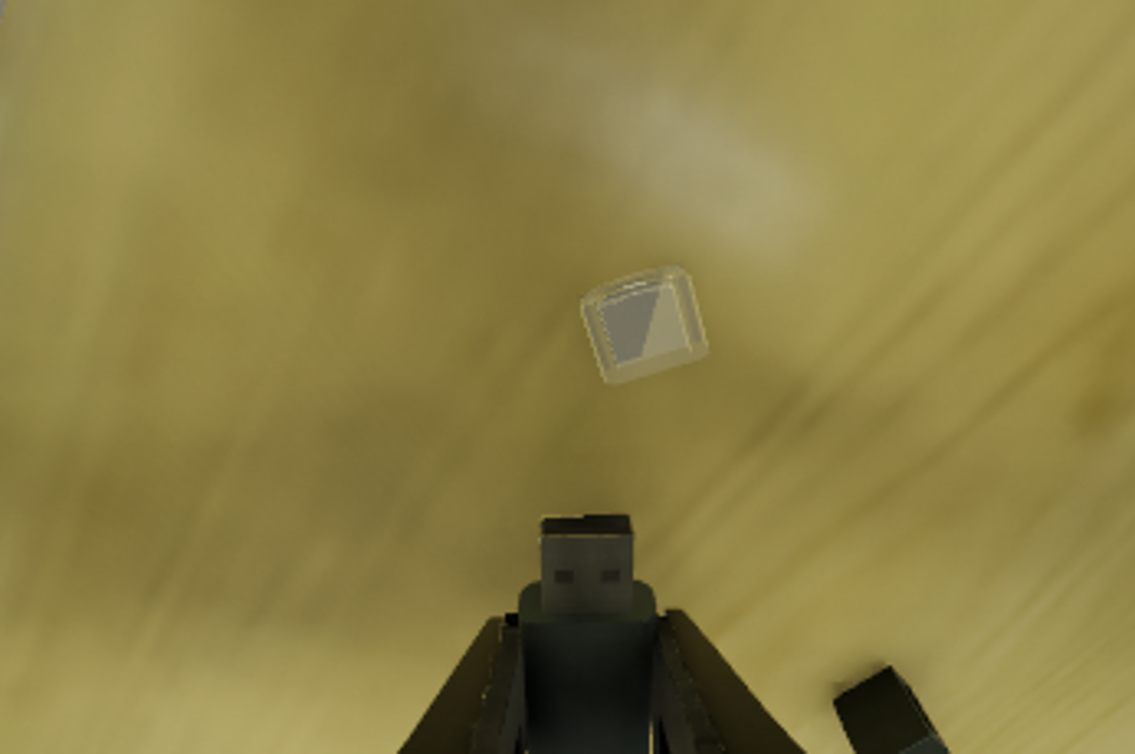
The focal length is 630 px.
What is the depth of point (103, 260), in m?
0.100
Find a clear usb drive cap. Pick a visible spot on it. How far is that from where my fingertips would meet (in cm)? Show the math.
Where the fingertips would meet: at (587, 650), depth ≈ 9.3 cm
Clear usb drive cap: at (628, 316), depth ≈ 9.9 cm
Ahead = object depth − fingertip depth = 9.9 − 9.3 = 0.6 cm
Right of the fingertips ≈ 0.6 cm
Down from the fingertips ≈ -4.9 cm
Straight-line distance = √(ahead² + right² + down²) = √(0.6² + 0.6² + (-4.9)²) = 5.0 cm
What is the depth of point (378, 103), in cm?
9.3
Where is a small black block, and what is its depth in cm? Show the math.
Location: (887, 716)
Edge pixels: (853, 749), (924, 708)
Span in pixels = √((924 − 853)² + (749 − 708)²) = 82 px
Real span ≈ 1.7 cm
Distance from the camera = focal length × real span ÷ span in pixels = 630 × 1.7 ÷ 82 = 13.1 cm
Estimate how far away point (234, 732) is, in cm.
14.4
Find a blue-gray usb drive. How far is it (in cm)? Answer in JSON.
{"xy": [592, 585], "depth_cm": 8.2}
